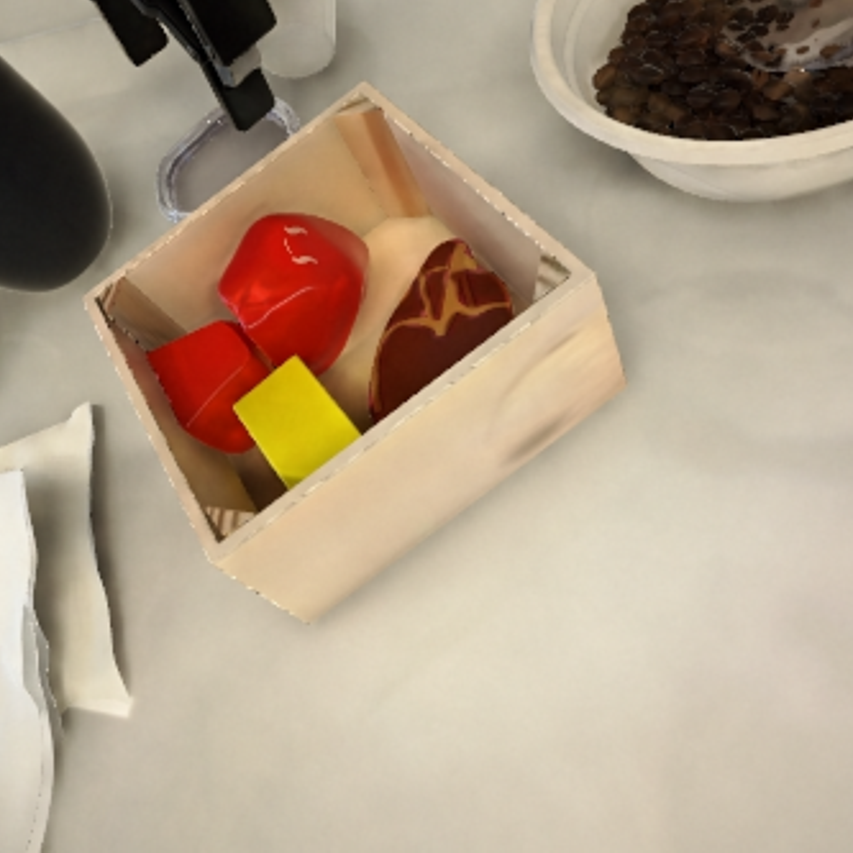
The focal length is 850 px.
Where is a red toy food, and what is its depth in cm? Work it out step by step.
Position in the image: (283, 270)
Edges: (230, 263), (355, 315)
Size in the image = √((355 − 230)² + (315 − 263)²) = 135 px
Real size ≈ 4.9 cm
Distance from the camera = focal length × real size ÷ size in the image = 850 × 4.9 ÷ 135 = 30.9 cm
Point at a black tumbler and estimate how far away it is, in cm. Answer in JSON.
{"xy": [3, 203], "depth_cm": 36.6}
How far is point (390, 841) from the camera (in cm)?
23.9
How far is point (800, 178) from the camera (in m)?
0.26
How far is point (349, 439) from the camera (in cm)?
27.1
